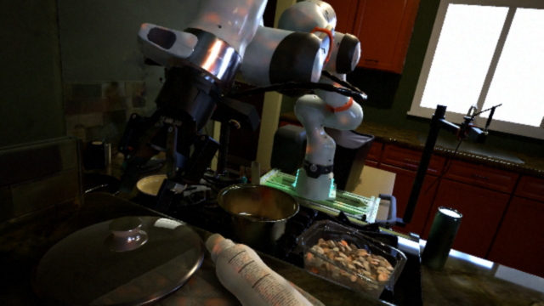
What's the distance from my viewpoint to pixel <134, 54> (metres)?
1.141

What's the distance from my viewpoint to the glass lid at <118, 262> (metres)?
0.341

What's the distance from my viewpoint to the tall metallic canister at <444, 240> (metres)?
0.734

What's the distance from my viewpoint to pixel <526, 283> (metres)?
0.763

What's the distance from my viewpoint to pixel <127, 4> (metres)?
1.061

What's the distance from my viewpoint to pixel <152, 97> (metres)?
1.274

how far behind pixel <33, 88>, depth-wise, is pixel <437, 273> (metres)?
0.348

